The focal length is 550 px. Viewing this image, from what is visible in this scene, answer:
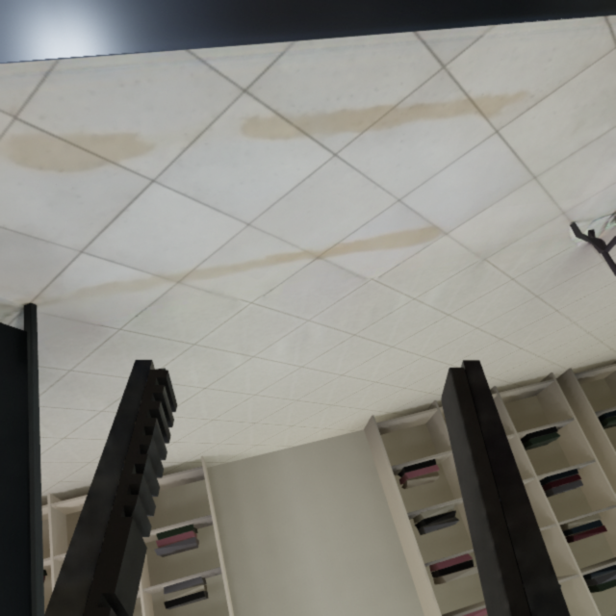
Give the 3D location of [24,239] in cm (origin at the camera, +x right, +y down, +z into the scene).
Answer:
(-93.9, -22.8, 183.4)

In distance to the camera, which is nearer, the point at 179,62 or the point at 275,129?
the point at 179,62

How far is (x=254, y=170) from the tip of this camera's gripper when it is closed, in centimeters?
179.1

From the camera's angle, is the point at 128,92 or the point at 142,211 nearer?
the point at 128,92

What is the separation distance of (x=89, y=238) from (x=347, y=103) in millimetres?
982

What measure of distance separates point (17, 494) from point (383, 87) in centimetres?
171.7

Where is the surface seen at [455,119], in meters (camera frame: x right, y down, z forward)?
(0.501, -0.638, 1.878)

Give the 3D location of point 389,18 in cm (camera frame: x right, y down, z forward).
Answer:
(4.0, -14.2, 27.1)

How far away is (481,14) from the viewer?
0.931 feet

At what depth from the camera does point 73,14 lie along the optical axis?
0.23 meters

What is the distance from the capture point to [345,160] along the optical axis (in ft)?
6.27

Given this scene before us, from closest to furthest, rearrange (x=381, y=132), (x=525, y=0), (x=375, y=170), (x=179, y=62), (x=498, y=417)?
(x=498, y=417) < (x=525, y=0) < (x=179, y=62) < (x=381, y=132) < (x=375, y=170)

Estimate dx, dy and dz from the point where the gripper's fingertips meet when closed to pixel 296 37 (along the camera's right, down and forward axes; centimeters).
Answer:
(-0.5, -14.7, 14.5)

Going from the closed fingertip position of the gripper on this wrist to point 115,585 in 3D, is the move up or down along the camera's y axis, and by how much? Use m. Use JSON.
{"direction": "down", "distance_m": 0.026}

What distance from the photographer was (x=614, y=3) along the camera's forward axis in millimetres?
301

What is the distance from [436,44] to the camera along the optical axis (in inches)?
62.25

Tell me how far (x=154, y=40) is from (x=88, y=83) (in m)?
1.33

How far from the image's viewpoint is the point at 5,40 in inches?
9.11

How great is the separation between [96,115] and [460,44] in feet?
3.44

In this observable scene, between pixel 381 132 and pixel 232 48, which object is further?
pixel 381 132

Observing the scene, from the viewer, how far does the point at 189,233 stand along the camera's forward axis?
2037mm

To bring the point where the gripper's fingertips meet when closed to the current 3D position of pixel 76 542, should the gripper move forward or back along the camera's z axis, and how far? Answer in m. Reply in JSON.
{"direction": "back", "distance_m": 0.032}

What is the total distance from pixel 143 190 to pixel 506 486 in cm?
182.5

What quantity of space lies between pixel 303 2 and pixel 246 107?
143.0 centimetres

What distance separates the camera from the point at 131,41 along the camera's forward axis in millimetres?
246

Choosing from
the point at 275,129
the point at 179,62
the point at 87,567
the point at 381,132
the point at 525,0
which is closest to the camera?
the point at 87,567

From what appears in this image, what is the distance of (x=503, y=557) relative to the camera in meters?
0.09
